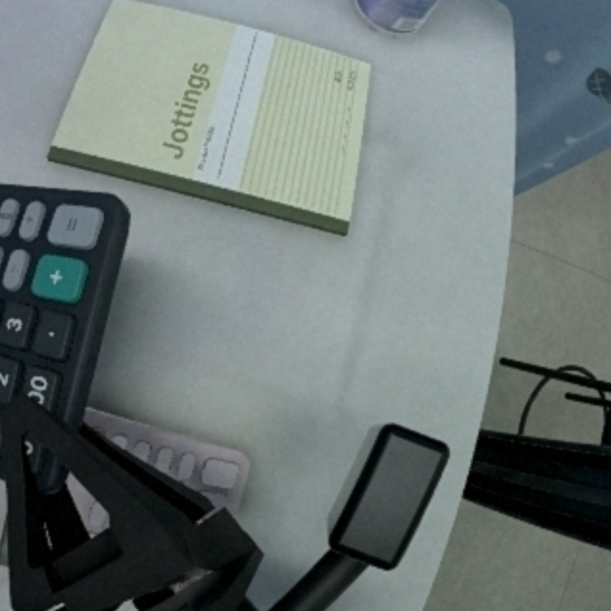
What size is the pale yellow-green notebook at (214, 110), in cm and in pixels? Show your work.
Physical size ≈ 21.2 cm
Endpoints: (78, 76), (361, 148)
Size in the image = sqrt((361 - 78)^2 + (148 - 76)^2) = 292 px
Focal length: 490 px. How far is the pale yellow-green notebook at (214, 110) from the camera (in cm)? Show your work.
Distance from the camera = focal length * physical size / size in the image = 490 * 21.2 / 292 = 35.6 cm
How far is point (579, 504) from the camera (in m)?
0.36
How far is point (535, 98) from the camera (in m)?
0.58
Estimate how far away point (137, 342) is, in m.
0.30
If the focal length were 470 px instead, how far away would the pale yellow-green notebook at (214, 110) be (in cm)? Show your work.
Distance from the camera = focal length * physical size / size in the image = 470 * 21.2 / 292 = 34.1 cm
